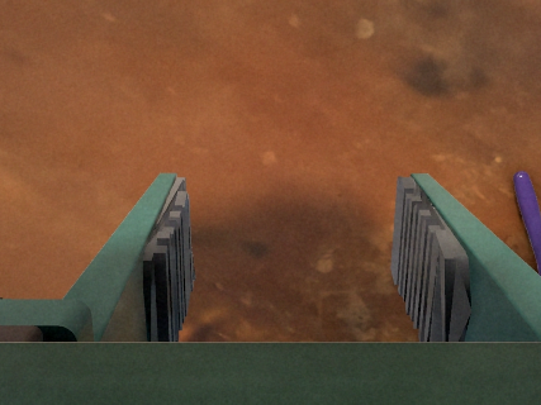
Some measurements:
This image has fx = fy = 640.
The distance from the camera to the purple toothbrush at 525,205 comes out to 17.4 inches.
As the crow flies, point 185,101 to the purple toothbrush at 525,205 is 9.5 inches.
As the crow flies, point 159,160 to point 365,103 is 5.7 inches.
